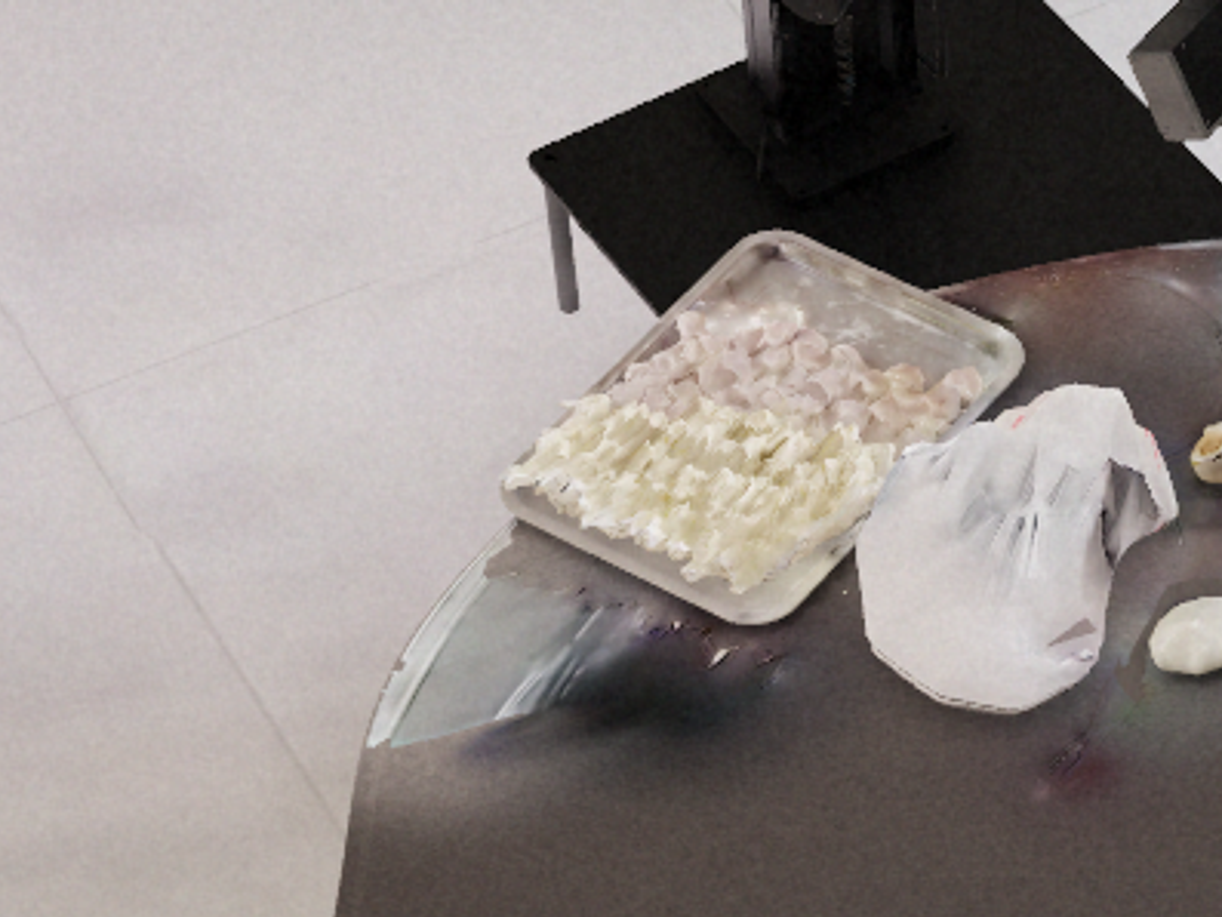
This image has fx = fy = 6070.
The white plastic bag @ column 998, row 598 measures 19 cm across.
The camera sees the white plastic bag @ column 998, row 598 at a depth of 440 cm.
